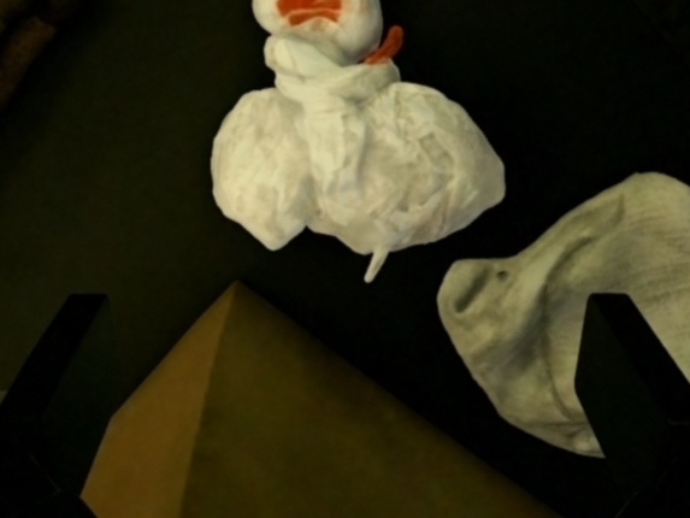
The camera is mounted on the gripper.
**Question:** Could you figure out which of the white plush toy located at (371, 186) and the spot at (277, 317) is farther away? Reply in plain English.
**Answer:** Depth comparison of the white plush toy located at (371, 186) and the spot at (277, 317): the farther is the spot at (277, 317).

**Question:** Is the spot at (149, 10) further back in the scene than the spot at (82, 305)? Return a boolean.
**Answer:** True

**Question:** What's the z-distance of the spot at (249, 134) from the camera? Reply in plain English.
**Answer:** The estimated depth of the spot at (249, 134) from the camera is 42.4 centimetres.

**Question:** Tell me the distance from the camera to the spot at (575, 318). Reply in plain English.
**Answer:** The range from the camera to the spot at (575, 318) is 49.7 centimetres.

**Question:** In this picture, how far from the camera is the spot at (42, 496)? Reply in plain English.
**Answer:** The camera is separated from the spot at (42, 496) by 9.4 centimetres.

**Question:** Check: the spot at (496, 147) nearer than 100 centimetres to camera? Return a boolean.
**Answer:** True

